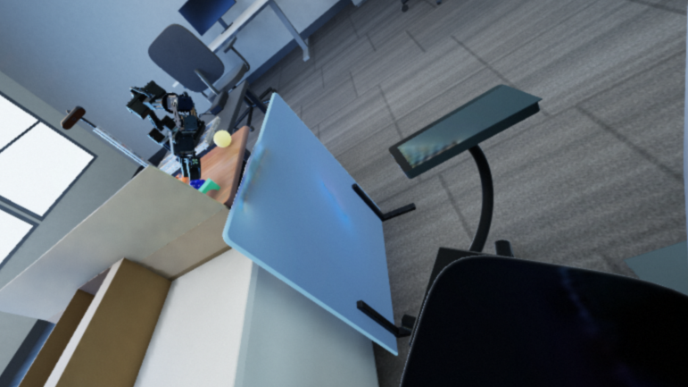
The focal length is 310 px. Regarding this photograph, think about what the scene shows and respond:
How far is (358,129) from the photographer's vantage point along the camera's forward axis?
1.880 m

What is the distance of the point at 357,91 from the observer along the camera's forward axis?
218.3cm

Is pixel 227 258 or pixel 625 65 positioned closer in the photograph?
pixel 227 258

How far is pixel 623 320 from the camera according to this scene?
0.416 m

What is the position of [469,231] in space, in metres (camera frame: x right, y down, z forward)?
(0.407, 0.123, 1.103)

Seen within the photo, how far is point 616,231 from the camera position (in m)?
0.889

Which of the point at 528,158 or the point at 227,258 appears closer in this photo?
the point at 227,258

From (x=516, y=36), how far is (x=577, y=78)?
47.9 centimetres

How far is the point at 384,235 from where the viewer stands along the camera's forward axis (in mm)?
1291

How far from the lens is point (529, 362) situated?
437 mm

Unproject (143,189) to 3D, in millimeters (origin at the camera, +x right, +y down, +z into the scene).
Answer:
(-404, -8, 572)

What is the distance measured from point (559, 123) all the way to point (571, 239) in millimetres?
453

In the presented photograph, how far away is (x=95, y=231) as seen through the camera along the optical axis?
64.1cm

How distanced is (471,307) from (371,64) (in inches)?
83.97

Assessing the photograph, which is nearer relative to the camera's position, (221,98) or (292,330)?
(292,330)

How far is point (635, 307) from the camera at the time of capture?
16.45 inches

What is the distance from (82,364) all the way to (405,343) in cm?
82.6

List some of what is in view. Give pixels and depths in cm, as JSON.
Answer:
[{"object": "cardboard panel", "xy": [136, 213], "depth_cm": 61.9}, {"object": "open box", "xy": [120, 317], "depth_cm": 66.8}]
